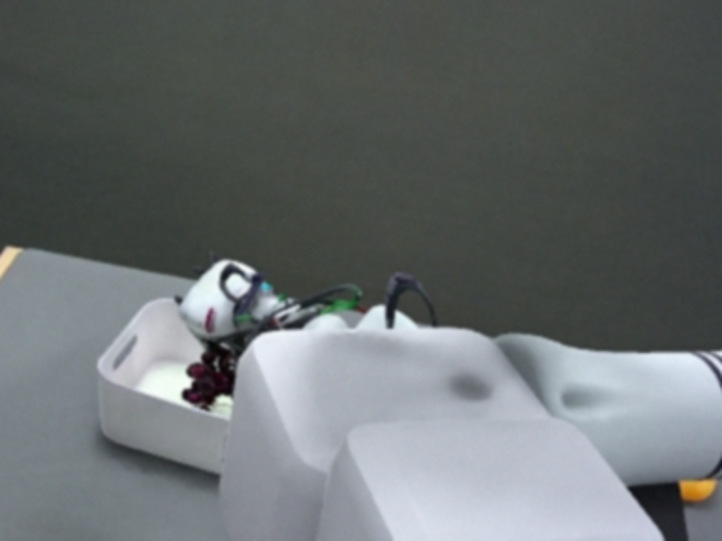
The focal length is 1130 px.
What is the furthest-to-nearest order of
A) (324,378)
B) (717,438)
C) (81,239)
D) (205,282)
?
(81,239) → (205,282) → (717,438) → (324,378)

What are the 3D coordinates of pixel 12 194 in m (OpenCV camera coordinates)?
(-0.557, -0.122, 1.792)

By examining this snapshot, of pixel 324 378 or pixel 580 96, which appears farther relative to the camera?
pixel 580 96

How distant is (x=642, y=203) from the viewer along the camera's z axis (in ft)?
5.83

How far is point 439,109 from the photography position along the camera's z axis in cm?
171.3

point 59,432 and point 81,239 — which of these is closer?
point 59,432

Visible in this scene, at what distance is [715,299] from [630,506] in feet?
4.56

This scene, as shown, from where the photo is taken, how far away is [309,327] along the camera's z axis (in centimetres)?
113.8

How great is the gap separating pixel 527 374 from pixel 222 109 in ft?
3.72

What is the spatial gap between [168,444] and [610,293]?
853 mm

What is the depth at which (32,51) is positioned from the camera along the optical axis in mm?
1684

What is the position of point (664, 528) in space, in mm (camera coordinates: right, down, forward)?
(185, 158, 700)

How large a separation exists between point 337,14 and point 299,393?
44.45 inches

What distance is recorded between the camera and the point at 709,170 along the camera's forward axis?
174.8 centimetres

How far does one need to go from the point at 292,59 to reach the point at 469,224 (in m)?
0.38

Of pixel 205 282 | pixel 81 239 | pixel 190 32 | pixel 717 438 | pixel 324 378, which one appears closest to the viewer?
pixel 324 378

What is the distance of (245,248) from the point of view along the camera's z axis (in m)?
1.83

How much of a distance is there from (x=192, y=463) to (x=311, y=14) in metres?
0.70

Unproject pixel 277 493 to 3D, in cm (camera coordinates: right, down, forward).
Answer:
(-4.3, 11.4, 58.1)

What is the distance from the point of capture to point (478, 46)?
166.7cm

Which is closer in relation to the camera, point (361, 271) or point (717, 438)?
point (717, 438)

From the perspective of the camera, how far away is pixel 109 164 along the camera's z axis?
5.790ft

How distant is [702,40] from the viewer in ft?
5.44
